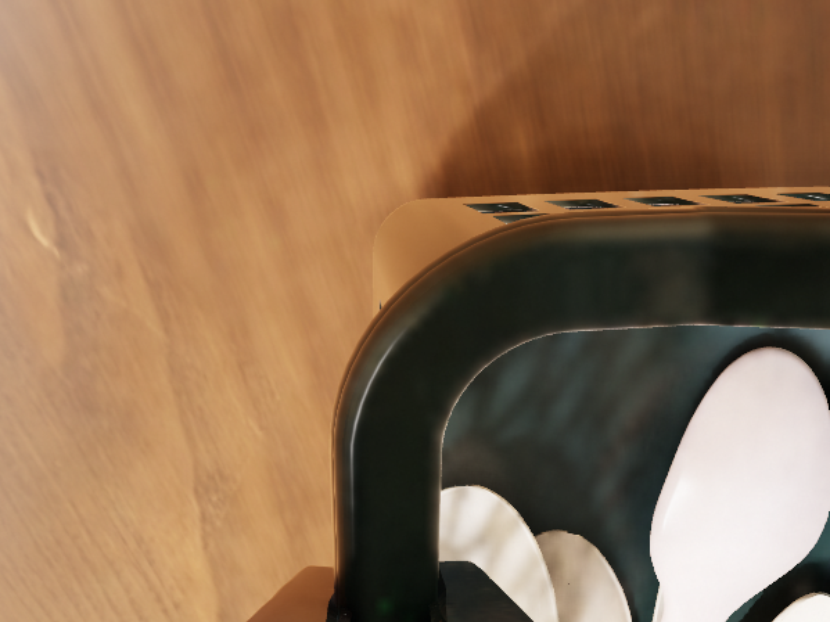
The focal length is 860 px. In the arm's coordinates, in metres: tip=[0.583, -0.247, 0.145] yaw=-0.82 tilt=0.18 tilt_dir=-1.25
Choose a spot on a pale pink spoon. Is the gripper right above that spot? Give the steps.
Pale pink spoon: at (757, 525)
Where the gripper would land: (312, 301)
Gap right in the image ≈ 0.075 m
Gap up in the image ≈ -0.033 m
Image right, in the arm's axes = (cos(yaw), sin(yaw)) = (cos(-0.82), sin(-0.82)) = (0.682, -0.731)
Image up, in the arm's axes = (-sin(yaw), cos(yaw)) = (0.731, 0.682)
Move = gap right · image right + gap up · image up = 0.075 · (0.682, -0.731) + (-0.033) · (0.731, 0.682) = (0.027, -0.077) m
New position = tip + move = (0.583, -0.247) + (0.027, -0.077) = (0.610, -0.324) m
Distance to move = √(0.027² + (-0.077)²) = 0.082 m
Lined up (within 0.02 m)? 0.082 ≥ 0.02, so no
